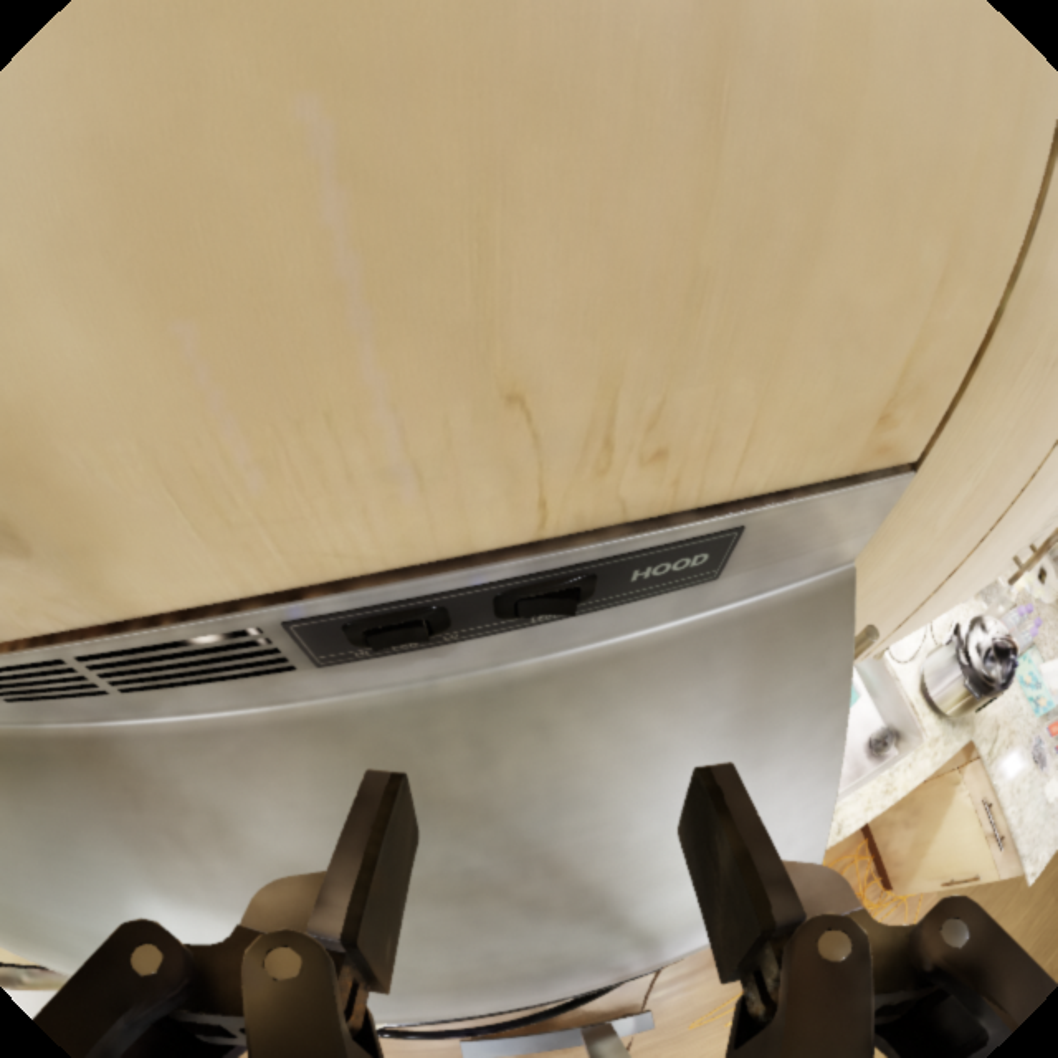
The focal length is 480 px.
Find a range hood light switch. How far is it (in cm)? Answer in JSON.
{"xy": [534, 605], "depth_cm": 14.1}
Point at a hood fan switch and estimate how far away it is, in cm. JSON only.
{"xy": [419, 630], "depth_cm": 13.3}
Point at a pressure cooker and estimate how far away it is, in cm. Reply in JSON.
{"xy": [948, 681], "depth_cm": 90.2}
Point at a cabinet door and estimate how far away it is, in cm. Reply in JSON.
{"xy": [933, 820], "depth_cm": 102.5}
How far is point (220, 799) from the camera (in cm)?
14.5
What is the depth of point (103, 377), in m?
0.061
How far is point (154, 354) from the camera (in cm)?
6.3
